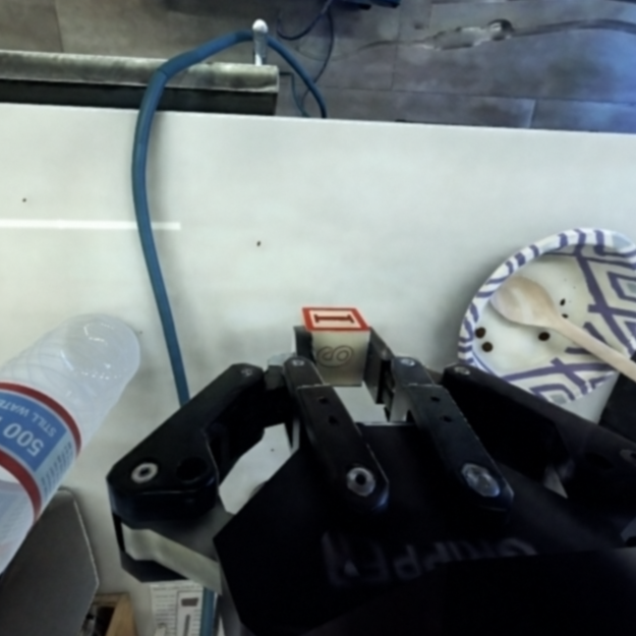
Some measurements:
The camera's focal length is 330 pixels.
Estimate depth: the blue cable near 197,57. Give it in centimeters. About 21.6 cm
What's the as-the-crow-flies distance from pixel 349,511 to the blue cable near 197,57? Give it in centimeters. About 28.4 cm
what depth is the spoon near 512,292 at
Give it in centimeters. About 28.0 cm
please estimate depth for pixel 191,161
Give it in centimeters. About 20.8 cm
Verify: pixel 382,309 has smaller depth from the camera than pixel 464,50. Yep
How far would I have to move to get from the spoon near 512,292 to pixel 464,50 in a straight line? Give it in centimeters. About 105.6 cm
